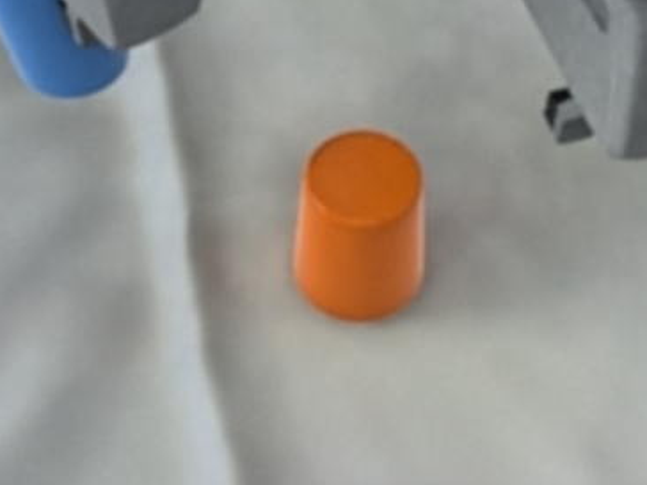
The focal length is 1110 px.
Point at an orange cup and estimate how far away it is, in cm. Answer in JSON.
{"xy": [351, 205], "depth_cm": 48.0}
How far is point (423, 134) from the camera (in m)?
0.604
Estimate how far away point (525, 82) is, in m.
0.630
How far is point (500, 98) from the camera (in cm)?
62.3
